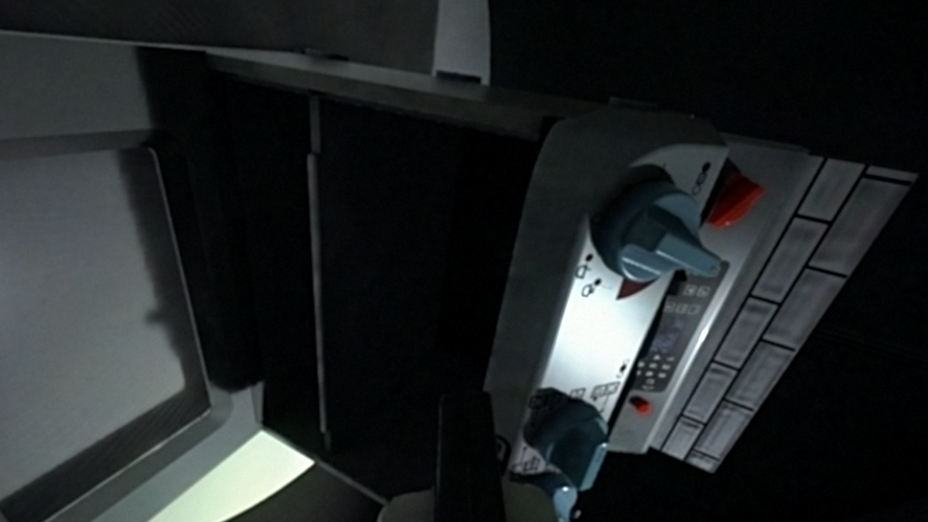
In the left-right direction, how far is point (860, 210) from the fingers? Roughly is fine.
0.32 metres to the right
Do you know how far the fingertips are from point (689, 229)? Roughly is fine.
0.12 metres
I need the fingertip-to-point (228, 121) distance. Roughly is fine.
0.30 metres
